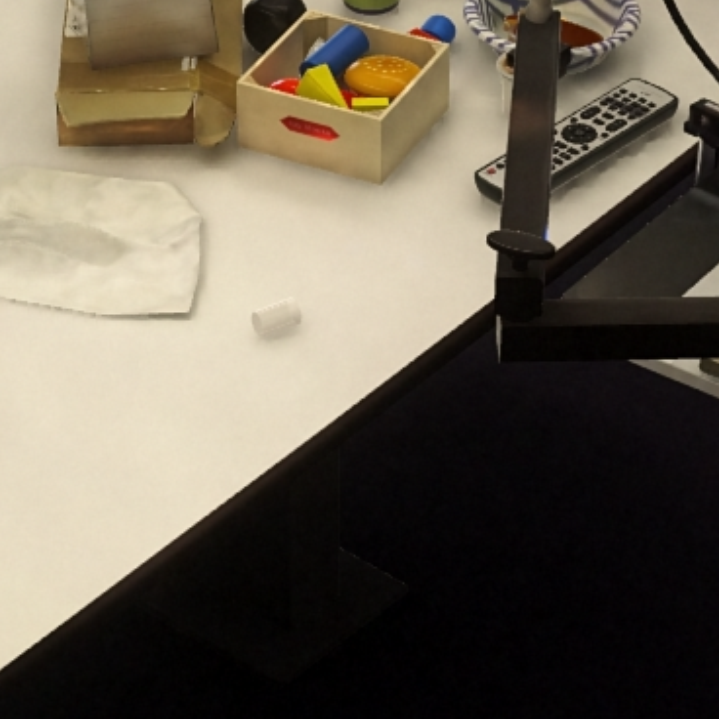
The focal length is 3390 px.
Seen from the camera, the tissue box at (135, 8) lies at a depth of 276 cm.
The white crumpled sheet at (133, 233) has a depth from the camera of 269 cm.
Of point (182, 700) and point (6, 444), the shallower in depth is point (6, 444).
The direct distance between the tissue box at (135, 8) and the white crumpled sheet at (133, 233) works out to 20 cm.
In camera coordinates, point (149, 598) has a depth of 346 cm.
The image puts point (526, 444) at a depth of 369 cm.
